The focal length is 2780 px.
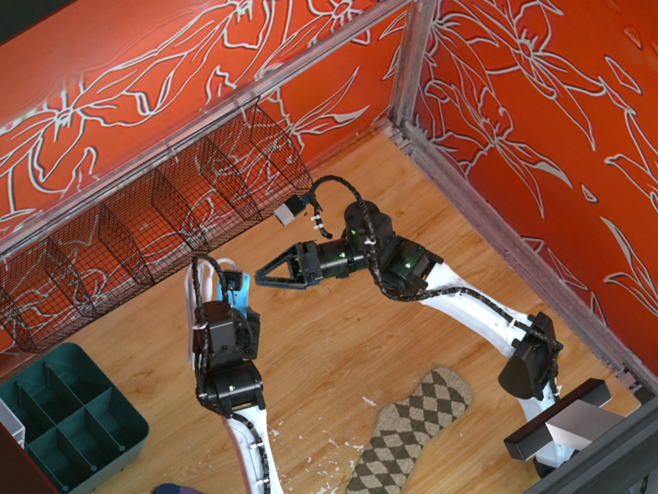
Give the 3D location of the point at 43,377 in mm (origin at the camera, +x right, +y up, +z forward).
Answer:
(-488, -222, 4748)

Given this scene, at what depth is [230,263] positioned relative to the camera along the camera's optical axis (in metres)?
4.44

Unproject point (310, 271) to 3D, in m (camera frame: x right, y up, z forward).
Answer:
(-0.030, -0.039, 4.371)

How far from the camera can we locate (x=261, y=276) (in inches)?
172.46

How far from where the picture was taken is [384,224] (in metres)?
4.34

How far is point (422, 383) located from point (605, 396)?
1033 millimetres

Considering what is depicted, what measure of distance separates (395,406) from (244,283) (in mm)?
509

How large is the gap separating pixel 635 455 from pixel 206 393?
745mm

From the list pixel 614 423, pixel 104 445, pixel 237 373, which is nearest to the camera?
pixel 614 423

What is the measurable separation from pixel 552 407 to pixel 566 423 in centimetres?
6.5

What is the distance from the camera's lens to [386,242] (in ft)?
14.34

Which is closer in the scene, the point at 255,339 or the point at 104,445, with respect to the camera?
the point at 255,339

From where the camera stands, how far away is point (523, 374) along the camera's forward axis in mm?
4377

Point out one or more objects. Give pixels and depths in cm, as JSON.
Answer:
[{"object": "black wire basket", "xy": [96, 317], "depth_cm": 449.3}]

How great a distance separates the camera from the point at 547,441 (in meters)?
3.78

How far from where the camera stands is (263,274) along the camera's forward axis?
445.2 centimetres

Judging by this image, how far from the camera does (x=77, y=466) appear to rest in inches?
184.35

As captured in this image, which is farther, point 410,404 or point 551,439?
point 410,404
